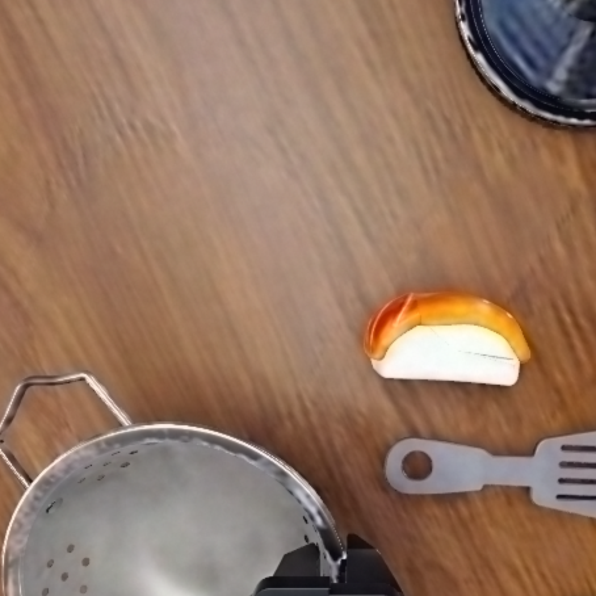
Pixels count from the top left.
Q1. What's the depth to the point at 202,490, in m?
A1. around 0.169m

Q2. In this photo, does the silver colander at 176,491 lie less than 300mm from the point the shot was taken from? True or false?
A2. true

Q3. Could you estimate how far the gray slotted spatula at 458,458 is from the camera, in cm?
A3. around 20.2cm

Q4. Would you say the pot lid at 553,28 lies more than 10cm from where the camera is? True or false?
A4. true

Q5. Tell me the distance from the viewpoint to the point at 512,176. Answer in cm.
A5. around 20.0cm

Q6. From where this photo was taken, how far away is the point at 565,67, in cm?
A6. around 19.5cm

